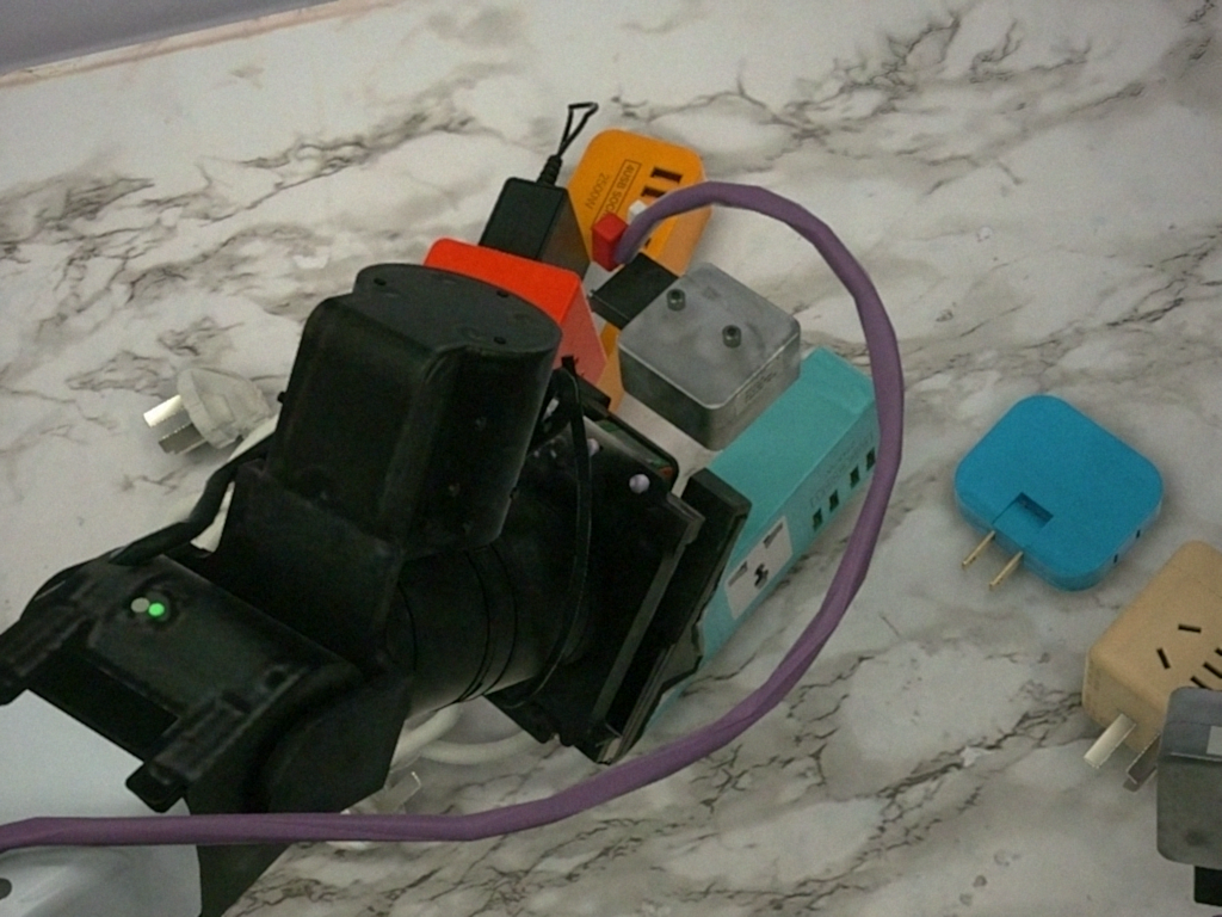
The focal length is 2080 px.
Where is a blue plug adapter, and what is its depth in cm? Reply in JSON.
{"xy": [1081, 461], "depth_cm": 75.4}
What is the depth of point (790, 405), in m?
0.745
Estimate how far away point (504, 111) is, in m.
0.890
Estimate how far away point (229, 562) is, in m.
0.543
